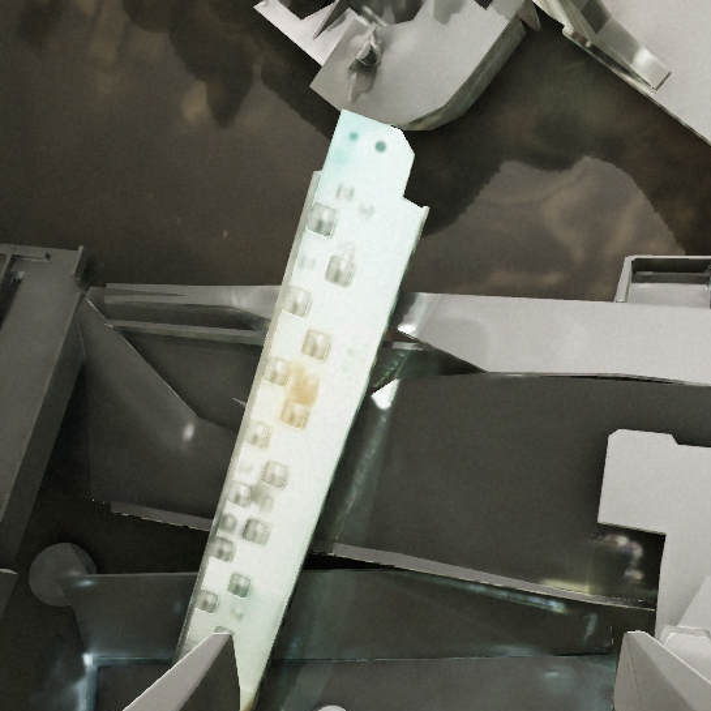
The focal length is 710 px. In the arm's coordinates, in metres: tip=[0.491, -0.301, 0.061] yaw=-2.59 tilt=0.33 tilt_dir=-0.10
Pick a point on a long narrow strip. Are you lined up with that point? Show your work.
Long narrow strip: pixel (277, 534)
Going straight down, the gripper lands at: (522, 436)
Gap right in the image ≈ -0.088 m
Gap up in the image ≈ -0.044 m
Image right, in the arm's axes = (cos(yaw), sin(yaw)) = (cos(-2.59), sin(-2.59)) = (-0.852, -0.524)
Image up, in the arm's axes = (-sin(yaw), cos(yaw)) = (0.524, -0.852)
Move = gap right × image right + gap up × image up = -0.088 × (-0.852, -0.524) + (-0.044) × (0.524, -0.852) = (0.052, 0.084) m
Goal = tip + move = (0.491, -0.301) + (0.052, 0.084) = (0.543, -0.217) m
Length of the move = √(0.052² + 0.084²) = 0.099 m
Lined up (within 0.02 m)? 0.099 ≥ 0.02, so no
